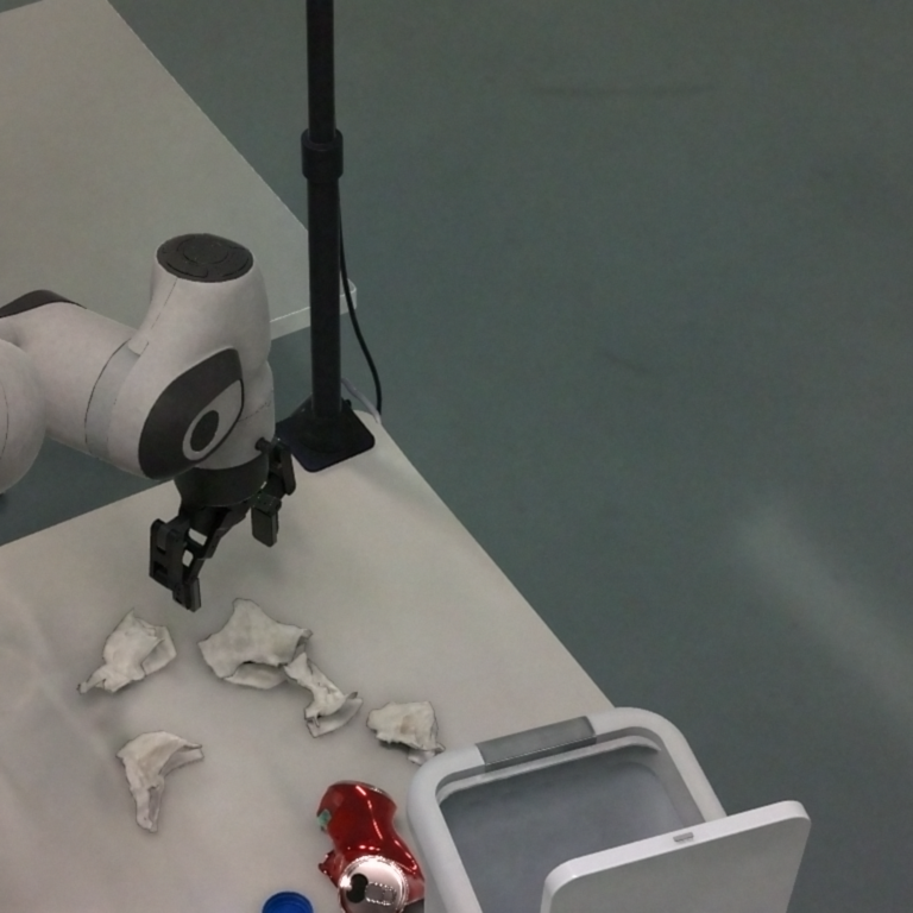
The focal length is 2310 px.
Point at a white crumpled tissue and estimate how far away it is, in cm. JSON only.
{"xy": [224, 646], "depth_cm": 195.6}
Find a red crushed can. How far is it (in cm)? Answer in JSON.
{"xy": [366, 835], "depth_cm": 179.8}
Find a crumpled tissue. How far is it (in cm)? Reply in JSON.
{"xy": [150, 643], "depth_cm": 194.2}
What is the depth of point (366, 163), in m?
3.656
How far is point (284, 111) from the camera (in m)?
3.746
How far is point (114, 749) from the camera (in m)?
1.890
